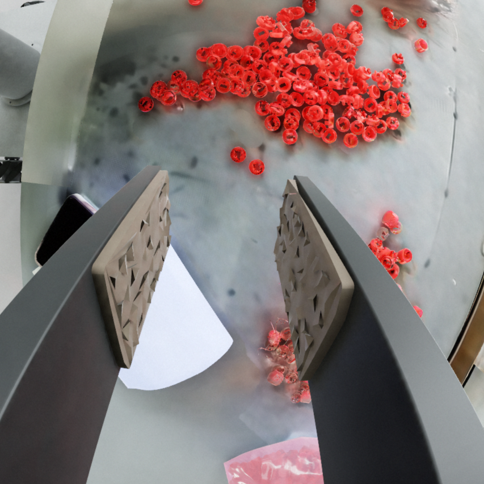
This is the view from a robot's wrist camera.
In this image, is pixel x=475, y=343 less than 90 centimeters from the tips of the fingers?
(A) No
(B) Yes
Answer: B
lateral offset of pixel x=196, y=363 from the gripper fingers?
(A) right: 2 centimeters
(B) left: 2 centimeters
Answer: B
How far in the gripper's pointing direction does pixel x=196, y=363 lie beyond the fingertips?
(A) 6 centimeters
(B) 4 centimeters
Answer: A
How far forward, along the gripper's axis, is pixel x=380, y=228 from the tips of the jaws?
(A) 15 centimeters
(B) 25 centimeters
Answer: A
how much up/down does the arm need to go, in the gripper frame, to face pixel x=380, y=228 straight on
(A) up: 8 centimeters
(B) down: 8 centimeters
Answer: B
Lateral shift needed to align the end effector with pixel x=380, y=228?
(A) left: 15 centimeters
(B) right: 15 centimeters
Answer: B
